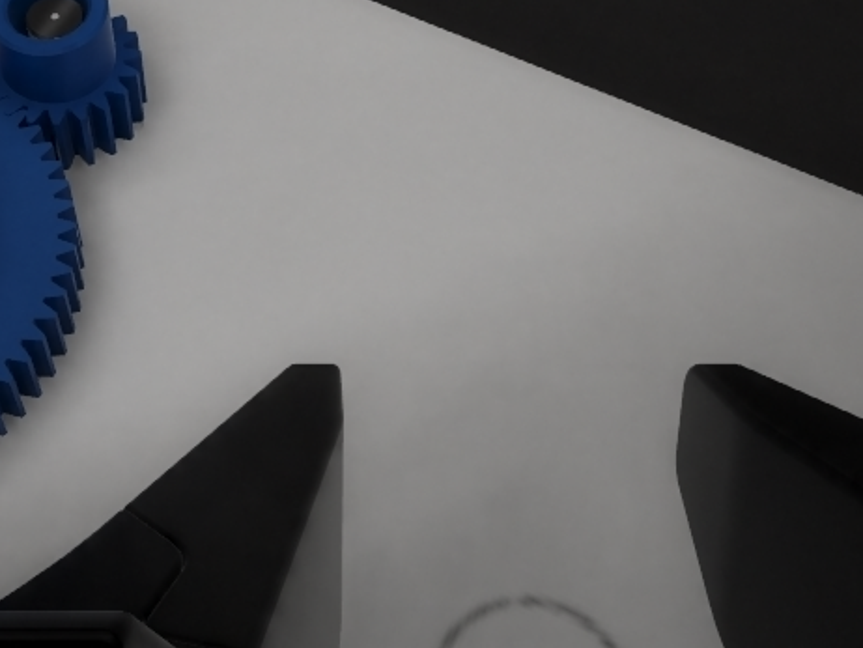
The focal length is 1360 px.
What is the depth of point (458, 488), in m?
0.165
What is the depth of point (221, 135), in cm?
19.1
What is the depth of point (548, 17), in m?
0.215
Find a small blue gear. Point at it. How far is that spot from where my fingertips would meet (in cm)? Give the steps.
Where the fingertips would meet: at (507, 425), depth ≈ 11.3 cm
Small blue gear: at (71, 83), depth ≈ 17.8 cm
Ahead = object depth − fingertip depth = 17.8 − 11.3 = 6.5 cm
Right of the fingertips ≈ -4.8 cm
Down from the fingertips ≈ -3.6 cm
Total distance = √(ahead² + right² + down²) = √(6.5² + (-4.8)² + (-3.6)²) = 8.8 cm
